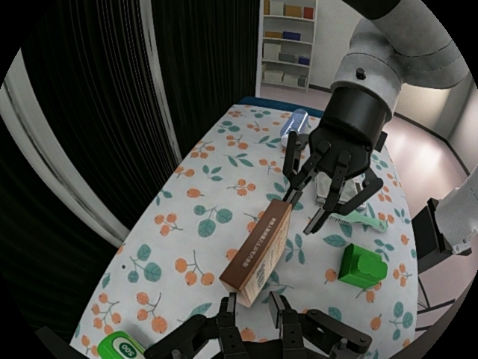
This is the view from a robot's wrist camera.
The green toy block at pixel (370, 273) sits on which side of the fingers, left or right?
Confirmed: right.
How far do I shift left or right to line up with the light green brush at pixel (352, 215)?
It's 20.4 cm to the right.
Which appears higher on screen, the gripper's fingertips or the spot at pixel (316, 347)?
The gripper's fingertips are higher in the photo.
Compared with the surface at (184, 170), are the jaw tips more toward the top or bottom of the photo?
The jaw tips are closer to the bottom edge than the surface at (184, 170).
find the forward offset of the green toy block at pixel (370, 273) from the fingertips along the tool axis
The green toy block at pixel (370, 273) is 3.4 cm ahead.
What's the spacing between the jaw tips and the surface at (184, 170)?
Around 32.7 cm to the surface at (184, 170).
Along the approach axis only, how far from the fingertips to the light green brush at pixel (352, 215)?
Around 13.6 cm to go.
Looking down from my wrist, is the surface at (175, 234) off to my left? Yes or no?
Yes.
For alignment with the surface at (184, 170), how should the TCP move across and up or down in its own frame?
Aligning the claw with the surface at (184, 170) in the gripper's frame takes 14.1 cm to the left and 17.0 cm up.
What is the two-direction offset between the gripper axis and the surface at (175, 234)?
In the gripper frame, pointing the fingers straight at the surface at (175, 234) calls for a shift of 12.6 cm to the left and 3.8 cm up.
